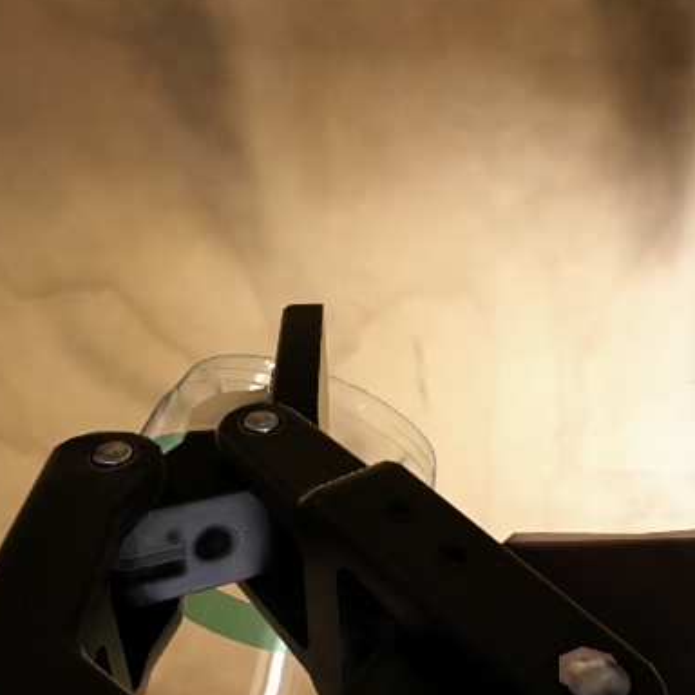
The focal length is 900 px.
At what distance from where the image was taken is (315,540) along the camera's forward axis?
0.097 meters

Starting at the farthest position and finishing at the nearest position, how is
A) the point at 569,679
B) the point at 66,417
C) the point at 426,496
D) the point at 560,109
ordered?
the point at 66,417 > the point at 560,109 > the point at 426,496 > the point at 569,679

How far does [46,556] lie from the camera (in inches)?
3.70

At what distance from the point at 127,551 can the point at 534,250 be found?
0.109 meters

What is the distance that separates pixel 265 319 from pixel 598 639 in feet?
0.434

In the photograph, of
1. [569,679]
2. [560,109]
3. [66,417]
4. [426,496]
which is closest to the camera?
[569,679]

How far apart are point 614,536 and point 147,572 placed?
58 mm

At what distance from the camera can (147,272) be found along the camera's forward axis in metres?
0.192

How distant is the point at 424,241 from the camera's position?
0.185 meters

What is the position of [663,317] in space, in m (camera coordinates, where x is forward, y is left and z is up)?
(0.193, -0.069, 0.006)

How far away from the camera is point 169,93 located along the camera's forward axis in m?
0.171

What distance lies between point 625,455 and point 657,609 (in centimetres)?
13.4

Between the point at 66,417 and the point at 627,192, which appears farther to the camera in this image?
the point at 66,417

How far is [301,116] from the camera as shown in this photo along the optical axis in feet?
0.564

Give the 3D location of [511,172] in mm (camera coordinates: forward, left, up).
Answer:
(176, -32, 34)

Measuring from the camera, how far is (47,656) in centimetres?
8.1

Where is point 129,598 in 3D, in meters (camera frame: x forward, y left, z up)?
(0.115, 0.028, -0.032)

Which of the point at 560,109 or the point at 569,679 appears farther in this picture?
the point at 560,109

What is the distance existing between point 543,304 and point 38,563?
0.420 ft

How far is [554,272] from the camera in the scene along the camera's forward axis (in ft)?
0.616

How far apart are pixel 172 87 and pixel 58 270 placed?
0.160 ft

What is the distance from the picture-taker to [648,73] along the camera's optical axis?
0.538 ft
